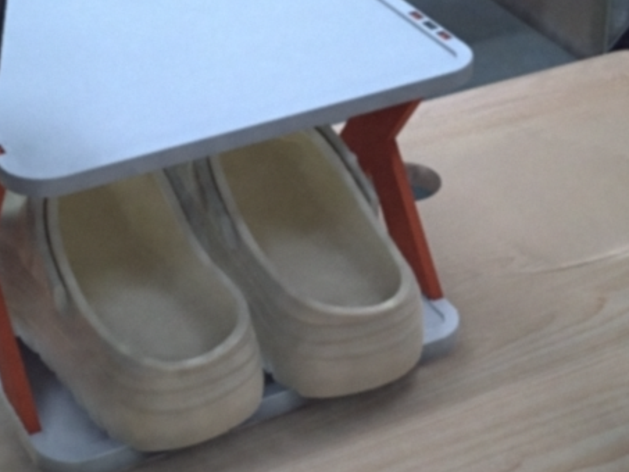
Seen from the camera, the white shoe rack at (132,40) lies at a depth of 80 centimeters.
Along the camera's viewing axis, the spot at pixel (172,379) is 75 centimeters out.
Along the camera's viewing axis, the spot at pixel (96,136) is 72 centimeters out.
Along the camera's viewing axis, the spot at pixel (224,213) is 83 centimeters out.
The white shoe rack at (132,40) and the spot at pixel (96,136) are 10 centimeters apart.
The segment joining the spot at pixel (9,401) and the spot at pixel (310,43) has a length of 23 centimeters.
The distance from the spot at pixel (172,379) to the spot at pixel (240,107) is 13 centimeters.
